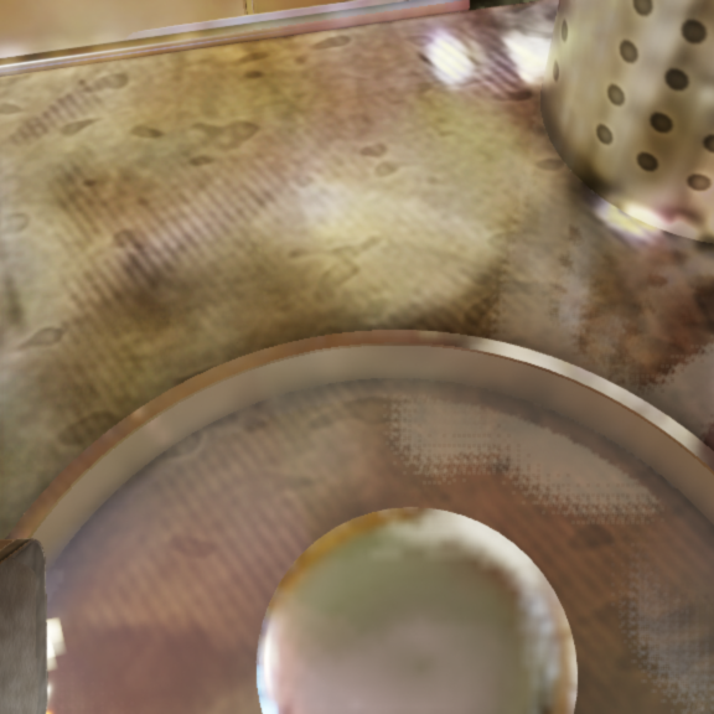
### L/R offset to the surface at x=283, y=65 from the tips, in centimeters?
left 3.2 cm

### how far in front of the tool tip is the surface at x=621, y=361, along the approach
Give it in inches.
about 4.8 in

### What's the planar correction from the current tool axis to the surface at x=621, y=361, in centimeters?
right 6.1 cm, then up 1.9 cm

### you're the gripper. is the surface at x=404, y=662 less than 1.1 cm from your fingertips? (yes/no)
no

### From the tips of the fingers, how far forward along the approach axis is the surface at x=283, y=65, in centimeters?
about 19.4 cm

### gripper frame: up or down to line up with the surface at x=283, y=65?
up

